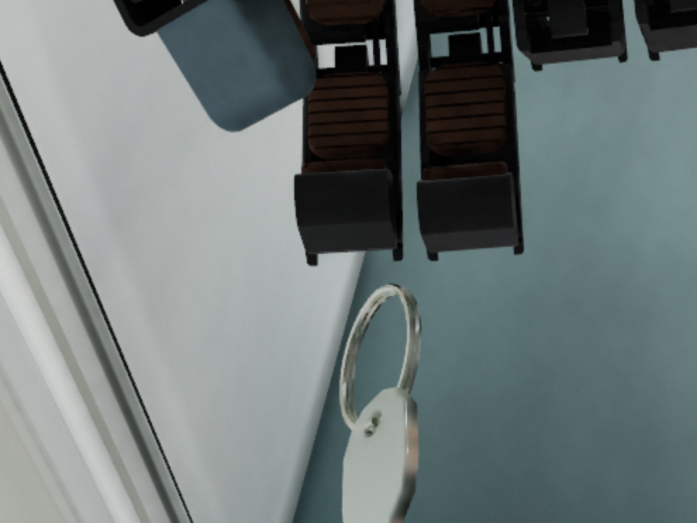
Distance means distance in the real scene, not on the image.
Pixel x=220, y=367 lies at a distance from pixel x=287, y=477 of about 227 mm.
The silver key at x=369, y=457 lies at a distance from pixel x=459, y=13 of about 129 mm.
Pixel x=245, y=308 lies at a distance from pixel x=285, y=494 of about 215 mm.
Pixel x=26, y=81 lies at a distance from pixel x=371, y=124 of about 446 mm.
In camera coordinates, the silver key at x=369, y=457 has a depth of 503 mm.
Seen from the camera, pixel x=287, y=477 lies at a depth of 1594 mm.
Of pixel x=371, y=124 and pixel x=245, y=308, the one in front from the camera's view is pixel x=371, y=124.
